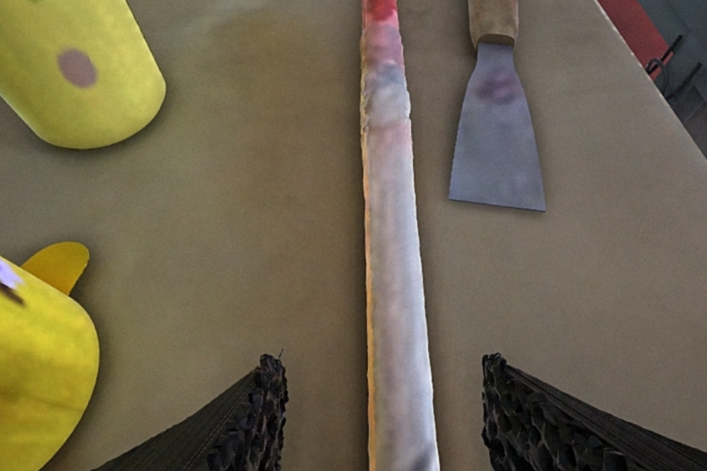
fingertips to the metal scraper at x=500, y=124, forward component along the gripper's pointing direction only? 11.4 cm ahead.
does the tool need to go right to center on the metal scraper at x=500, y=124 yes
